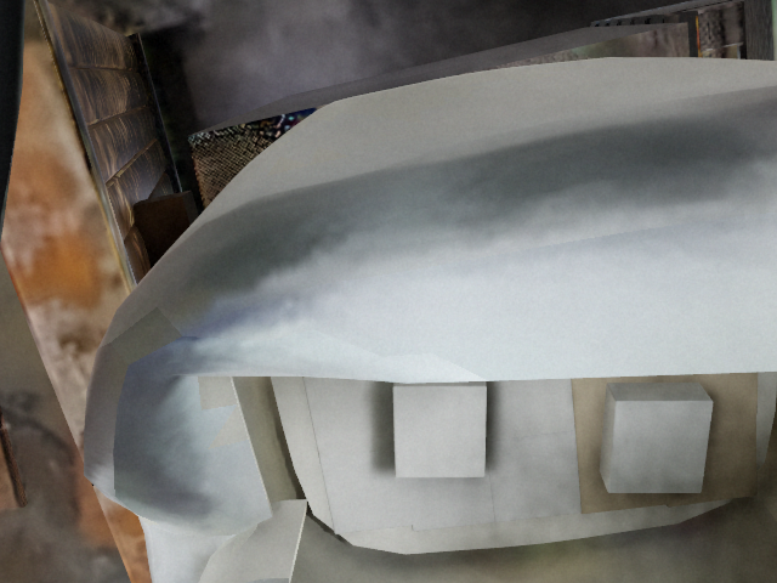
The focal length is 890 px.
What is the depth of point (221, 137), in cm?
55.4
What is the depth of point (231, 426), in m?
0.23
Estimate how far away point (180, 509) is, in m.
0.22
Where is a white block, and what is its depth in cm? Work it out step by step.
Position in the image: (661, 450)
Edges: (656, 382), (656, 492)
Size in pixels = 492 - 382 = 110 px
Real size: about 5.4 cm
Distance from the camera = focal length * real size / size in pixels = 890 * 5.4 / 110 = 43.7 cm
